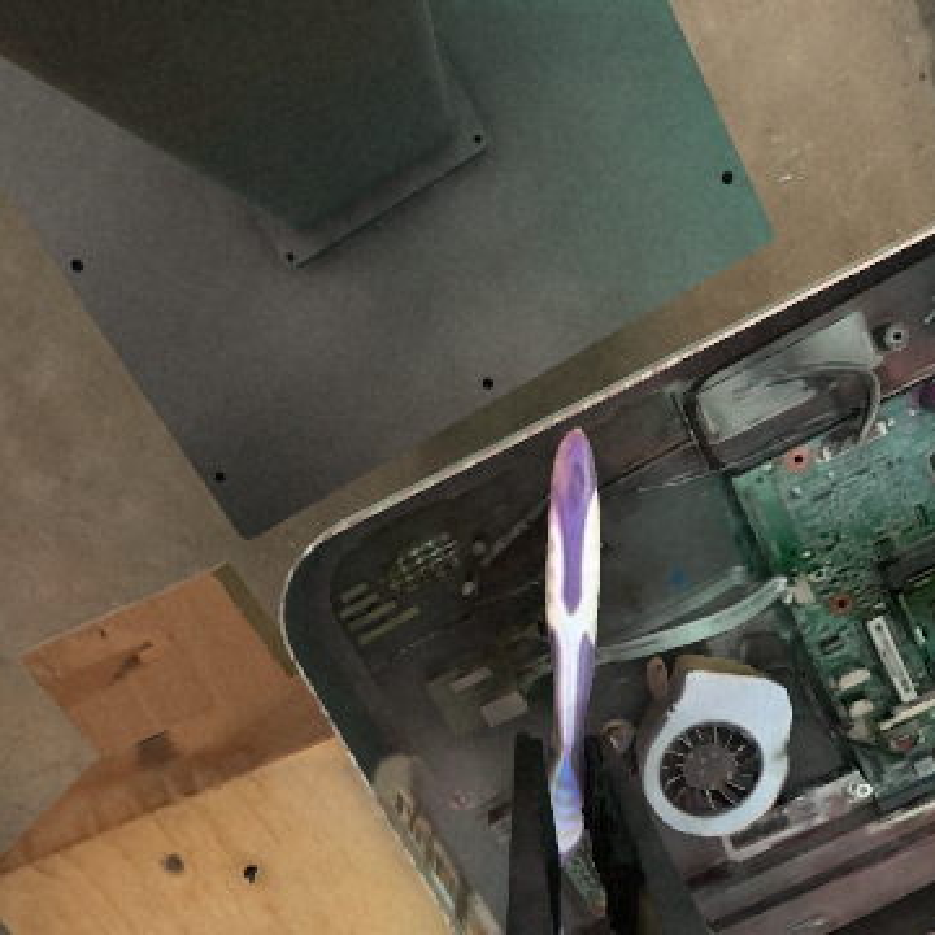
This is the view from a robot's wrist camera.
Q: Need the left-right offset of the cooling fan wrt the fingertips. Tell me briefly.
A: Should be 1.6 in right.
Q: How much more must the gripper move forward for its fingers to be level with the cooling fan? Tell me briefly.
A: Looks like 1.2 in.
